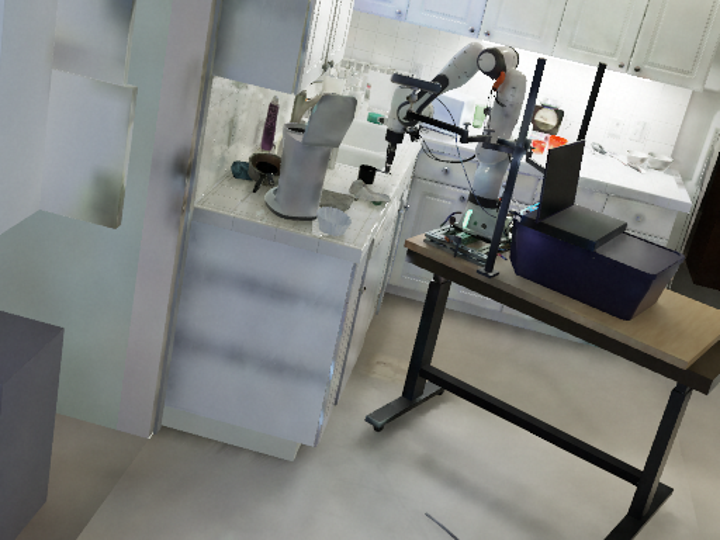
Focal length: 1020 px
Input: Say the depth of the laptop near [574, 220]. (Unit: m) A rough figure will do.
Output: approximately 3.8 m
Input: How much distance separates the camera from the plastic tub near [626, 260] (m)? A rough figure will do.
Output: approximately 3.6 m
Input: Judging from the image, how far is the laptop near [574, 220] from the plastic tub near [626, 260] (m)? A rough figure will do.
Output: approximately 0.3 m
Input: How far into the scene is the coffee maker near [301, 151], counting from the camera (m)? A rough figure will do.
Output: approximately 3.5 m
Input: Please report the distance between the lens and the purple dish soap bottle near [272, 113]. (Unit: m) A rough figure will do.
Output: approximately 4.3 m
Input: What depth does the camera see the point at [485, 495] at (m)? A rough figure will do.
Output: approximately 4.0 m
